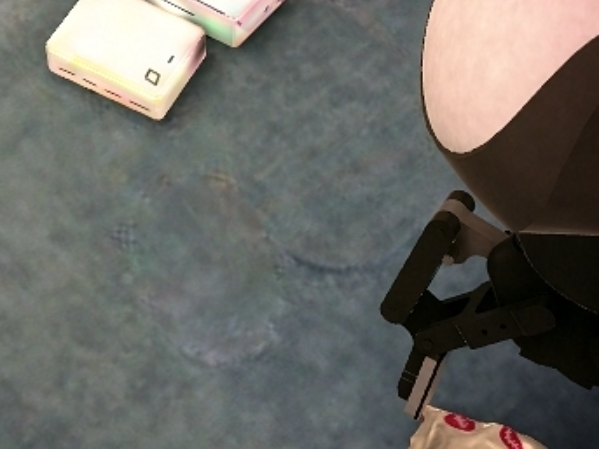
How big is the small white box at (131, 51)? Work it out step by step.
Physical size ≈ 7.4 cm
Edges: (64, 20), (190, 78)
Apparent size = √((190 - 64)² + (78 - 20)²) = 139 px
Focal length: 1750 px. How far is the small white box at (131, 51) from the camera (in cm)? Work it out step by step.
Depth = focal length × physical size / apparent size = 1750 × 7.4 / 139 = 93.2 cm
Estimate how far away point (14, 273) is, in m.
0.88
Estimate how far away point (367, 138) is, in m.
0.92
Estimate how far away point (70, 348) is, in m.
0.86
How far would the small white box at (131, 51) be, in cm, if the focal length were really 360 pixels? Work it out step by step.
Depth = focal length × physical size / apparent size = 360 × 7.4 / 139 = 19.2 cm
